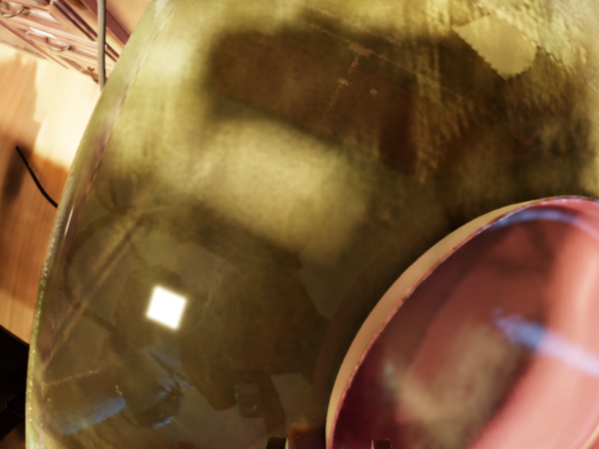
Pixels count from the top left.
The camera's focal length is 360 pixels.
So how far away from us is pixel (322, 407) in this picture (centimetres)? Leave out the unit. 13.2
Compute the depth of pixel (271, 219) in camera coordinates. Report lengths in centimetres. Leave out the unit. 12.7
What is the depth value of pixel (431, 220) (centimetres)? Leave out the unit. 13.0
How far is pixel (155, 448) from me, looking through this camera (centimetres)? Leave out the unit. 12.9
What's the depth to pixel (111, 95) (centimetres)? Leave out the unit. 12.1
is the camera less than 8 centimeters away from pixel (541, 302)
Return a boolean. False
